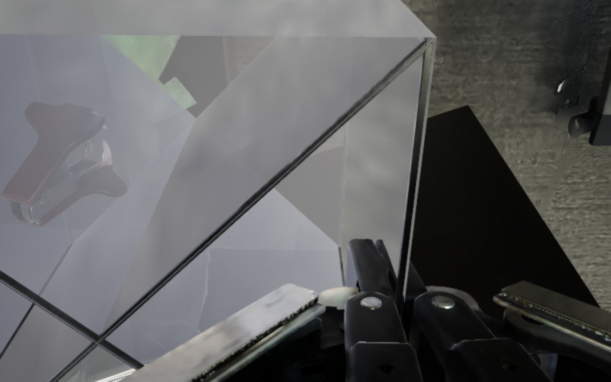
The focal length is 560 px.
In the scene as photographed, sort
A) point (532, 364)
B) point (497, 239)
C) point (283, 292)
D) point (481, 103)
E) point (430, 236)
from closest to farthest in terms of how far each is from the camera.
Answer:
point (532, 364)
point (283, 292)
point (497, 239)
point (430, 236)
point (481, 103)

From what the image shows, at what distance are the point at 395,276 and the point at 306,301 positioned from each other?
1.39 inches

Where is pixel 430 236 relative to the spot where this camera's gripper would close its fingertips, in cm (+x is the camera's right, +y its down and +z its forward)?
(9.3, 1.7, 33.3)

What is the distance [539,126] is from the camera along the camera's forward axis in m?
0.836

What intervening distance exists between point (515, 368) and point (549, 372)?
29 millimetres

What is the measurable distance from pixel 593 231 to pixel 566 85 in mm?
263

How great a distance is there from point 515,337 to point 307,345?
0.044 meters

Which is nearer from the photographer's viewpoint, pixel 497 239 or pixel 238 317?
pixel 238 317

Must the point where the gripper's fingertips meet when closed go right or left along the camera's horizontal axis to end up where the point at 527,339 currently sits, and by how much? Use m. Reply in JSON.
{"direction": "right", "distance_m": 0.026}

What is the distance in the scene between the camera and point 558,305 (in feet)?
0.378

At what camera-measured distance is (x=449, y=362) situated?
0.105 m

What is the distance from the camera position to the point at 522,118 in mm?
830

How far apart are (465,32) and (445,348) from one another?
2.419ft

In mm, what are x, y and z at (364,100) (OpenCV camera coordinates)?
(11, -17, 108)

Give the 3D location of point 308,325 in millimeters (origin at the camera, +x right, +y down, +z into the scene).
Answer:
(1, 28, 117)

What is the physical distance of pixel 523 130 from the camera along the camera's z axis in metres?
0.839

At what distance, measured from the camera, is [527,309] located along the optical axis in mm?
120

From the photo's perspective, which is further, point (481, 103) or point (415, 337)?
point (481, 103)

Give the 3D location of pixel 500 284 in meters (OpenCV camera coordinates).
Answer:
(0.146, 0.070, 0.419)

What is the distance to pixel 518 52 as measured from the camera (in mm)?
784

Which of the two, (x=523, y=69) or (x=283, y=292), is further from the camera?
(x=523, y=69)

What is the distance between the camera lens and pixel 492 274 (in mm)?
432

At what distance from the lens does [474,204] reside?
52.3 cm

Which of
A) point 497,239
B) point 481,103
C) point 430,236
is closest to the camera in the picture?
point 497,239

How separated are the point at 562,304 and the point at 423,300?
0.093ft

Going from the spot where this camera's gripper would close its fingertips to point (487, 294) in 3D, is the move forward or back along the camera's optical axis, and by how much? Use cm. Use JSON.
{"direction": "forward", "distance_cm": 24.5}

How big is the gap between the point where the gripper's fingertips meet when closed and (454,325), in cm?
5.7
